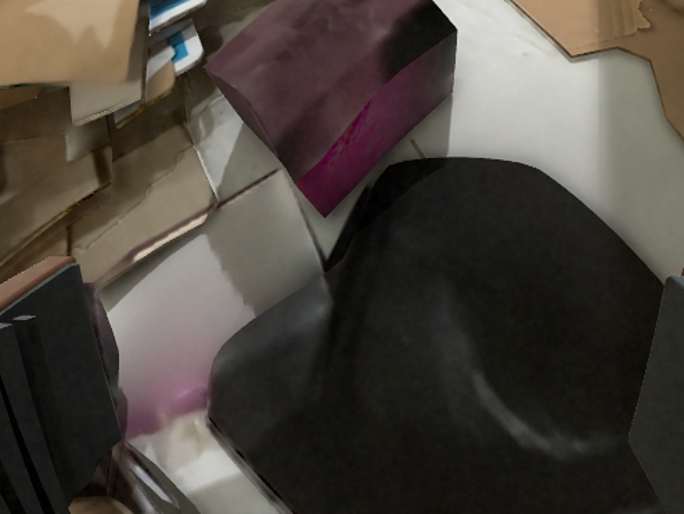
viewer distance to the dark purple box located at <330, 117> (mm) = 322
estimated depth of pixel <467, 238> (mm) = 333
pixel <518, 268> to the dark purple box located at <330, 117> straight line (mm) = 147
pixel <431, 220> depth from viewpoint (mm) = 343
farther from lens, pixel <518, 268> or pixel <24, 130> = pixel <24, 130>
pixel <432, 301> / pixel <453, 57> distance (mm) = 165
